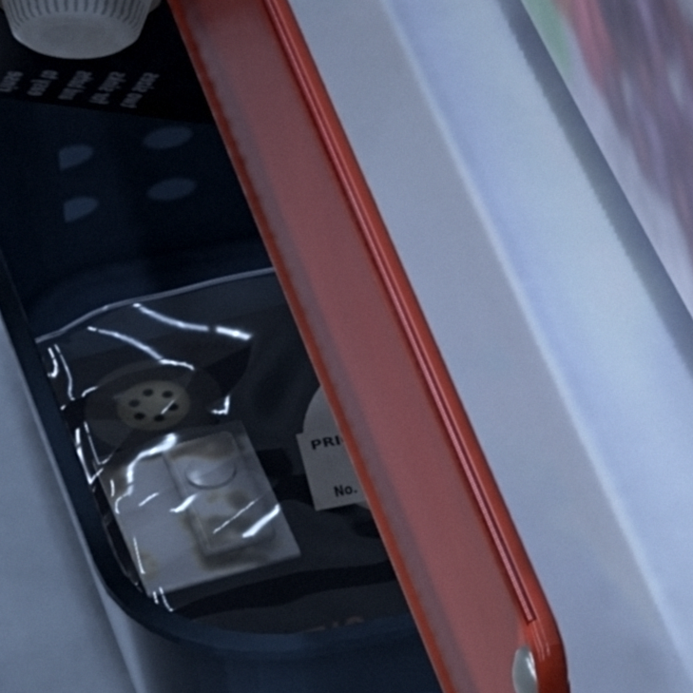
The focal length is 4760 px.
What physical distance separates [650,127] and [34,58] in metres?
0.42

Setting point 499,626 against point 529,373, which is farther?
point 529,373

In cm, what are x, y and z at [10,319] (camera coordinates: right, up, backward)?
(-7.8, 0.6, -111.1)

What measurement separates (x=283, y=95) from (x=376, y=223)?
6.1 cm

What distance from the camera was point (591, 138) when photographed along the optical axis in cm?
75.0

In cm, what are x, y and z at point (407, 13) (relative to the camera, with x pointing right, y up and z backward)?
(1.0, 5.4, -77.6)

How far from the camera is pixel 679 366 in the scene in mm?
706

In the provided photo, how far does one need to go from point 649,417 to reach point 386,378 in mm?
40

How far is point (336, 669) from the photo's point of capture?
3.405 ft

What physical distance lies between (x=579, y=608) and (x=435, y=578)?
1.42 inches

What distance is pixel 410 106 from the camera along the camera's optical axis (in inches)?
29.79

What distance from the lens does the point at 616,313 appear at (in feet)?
2.35

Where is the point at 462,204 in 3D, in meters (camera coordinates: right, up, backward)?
(0.018, 0.022, -0.737)

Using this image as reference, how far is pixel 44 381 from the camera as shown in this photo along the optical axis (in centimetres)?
109.4

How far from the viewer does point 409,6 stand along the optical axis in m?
0.78

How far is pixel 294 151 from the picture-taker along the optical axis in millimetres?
748

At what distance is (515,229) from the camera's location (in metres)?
0.73

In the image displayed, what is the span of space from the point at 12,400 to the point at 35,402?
0.359 ft

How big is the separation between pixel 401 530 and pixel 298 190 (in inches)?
2.55
